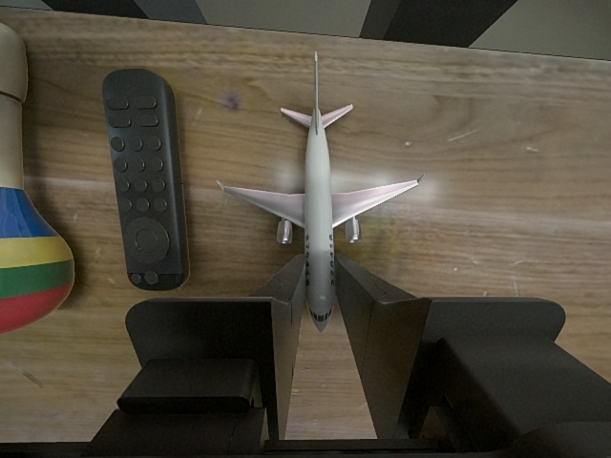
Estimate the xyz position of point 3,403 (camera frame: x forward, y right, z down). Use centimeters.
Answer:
(16.8, -26.4, 15.2)

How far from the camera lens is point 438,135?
0.456 feet

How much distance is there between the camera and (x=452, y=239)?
15.0 centimetres

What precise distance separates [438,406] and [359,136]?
14.4cm

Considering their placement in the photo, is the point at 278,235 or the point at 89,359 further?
the point at 89,359

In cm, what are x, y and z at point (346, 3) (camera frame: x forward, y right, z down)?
(88.0, 18.6, -103.3)

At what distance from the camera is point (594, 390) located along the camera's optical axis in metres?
0.031

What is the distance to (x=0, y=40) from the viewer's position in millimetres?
117

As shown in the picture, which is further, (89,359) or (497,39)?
(497,39)

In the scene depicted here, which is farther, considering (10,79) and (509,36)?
(509,36)

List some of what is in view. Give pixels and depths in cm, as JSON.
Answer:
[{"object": "toy airplane", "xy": [325, 213], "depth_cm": 10.7}]

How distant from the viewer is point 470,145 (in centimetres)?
14.0

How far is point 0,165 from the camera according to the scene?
0.118 metres

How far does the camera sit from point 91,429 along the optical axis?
172 mm

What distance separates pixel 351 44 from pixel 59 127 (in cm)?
21.3

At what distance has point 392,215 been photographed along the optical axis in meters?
0.147

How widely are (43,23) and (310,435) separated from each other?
14.68 inches
